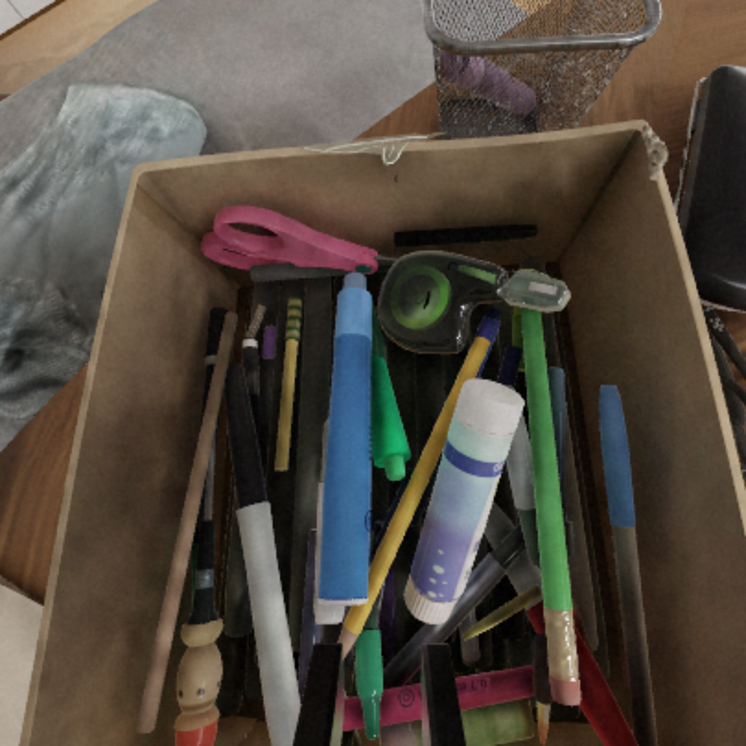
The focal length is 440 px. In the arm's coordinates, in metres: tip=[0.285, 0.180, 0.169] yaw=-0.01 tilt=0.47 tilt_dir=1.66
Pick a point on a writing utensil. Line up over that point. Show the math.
Writing utensil: at (630, 599)
Where the gripper would land: (395, 592)
Gap right in the picture ≈ 0.084 m
Gap up in the picture ≈ 0.007 m
Picture right, in the arm's axes = (cos(yaw), sin(yaw)) = (cos(-0.01), sin(-0.01)) = (1.000, -0.010)
Picture up, in the arm's axes = (-sin(yaw), cos(yaw)) = (0.010, 1.000)
Move = gap right * picture right + gap up * picture up = 0.084 * (1.000, -0.010) + 0.007 * (0.010, 1.000) = (0.084, 0.006) m
Goal = tip + move = (0.285, 0.180) + (0.084, 0.006) = (0.369, 0.186) m
Distance to move = sqrt(0.084^2 + 0.006^2) = 0.084 m
Already lined up (within 0.02 m)? 0.084 >= 0.02, so no
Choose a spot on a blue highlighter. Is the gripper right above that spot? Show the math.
Blue highlighter: at (339, 540)
Where the gripper would land: (395, 592)
Gap right in the picture ≈ -0.016 m
Gap up in the picture ≈ 0.027 m
Picture right, in the arm's axes = (cos(yaw), sin(yaw)) = (cos(-0.01), sin(-0.01)) = (1.000, -0.010)
Picture up, in the arm's axes = (-sin(yaw), cos(yaw)) = (0.010, 1.000)
Move = gap right * picture right + gap up * picture up = -0.016 * (1.000, -0.010) + 0.027 * (0.010, 1.000) = (-0.016, 0.027) m
Goal = tip + move = (0.285, 0.180) + (-0.016, 0.027) = (0.269, 0.207) m
Distance to move = sqrt((-0.016)^2 + 0.027^2) = 0.031 m
Lined up (within 0.02 m)? 0.031 >= 0.02, so no
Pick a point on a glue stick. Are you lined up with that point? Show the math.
Glue stick: at (441, 555)
Where the gripper would land: (395, 592)
Gap right in the picture ≈ 0.019 m
Gap up in the picture ≈ 0.020 m
Picture right, in the arm's axes = (cos(yaw), sin(yaw)) = (cos(-0.01), sin(-0.01)) = (1.000, -0.010)
Picture up, in the arm's axes = (-sin(yaw), cos(yaw)) = (0.010, 1.000)
Move = gap right * picture right + gap up * picture up = 0.019 * (1.000, -0.010) + 0.020 * (0.010, 1.000) = (0.019, 0.020) m
Goal = tip + move = (0.285, 0.180) + (0.019, 0.020) = (0.304, 0.200) m
Distance to move = sqrt(0.019^2 + 0.020^2) = 0.028 m
Lined up (within 0.02 m)? 0.028 >= 0.02, so no
